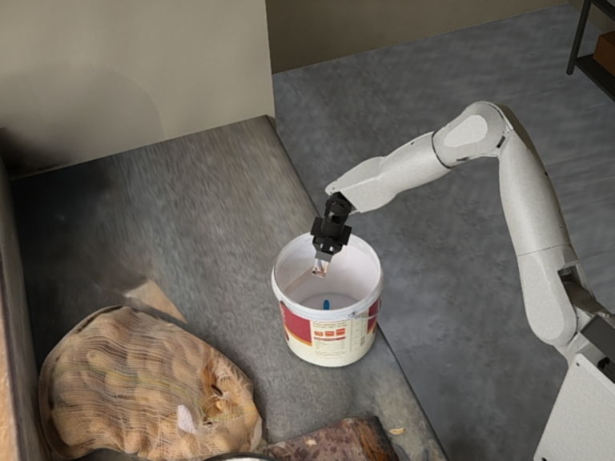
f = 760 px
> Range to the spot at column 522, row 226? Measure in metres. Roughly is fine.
Approximately 1.6 meters
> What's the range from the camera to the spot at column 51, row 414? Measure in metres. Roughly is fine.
Approximately 2.0 meters
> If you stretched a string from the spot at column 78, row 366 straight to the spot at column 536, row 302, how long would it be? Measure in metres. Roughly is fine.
Approximately 1.2 meters
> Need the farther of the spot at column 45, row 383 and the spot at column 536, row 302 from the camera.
The spot at column 45, row 383
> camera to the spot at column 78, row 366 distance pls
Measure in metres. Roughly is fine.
Approximately 2.1 meters
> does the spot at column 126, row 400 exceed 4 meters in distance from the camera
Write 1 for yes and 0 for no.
0
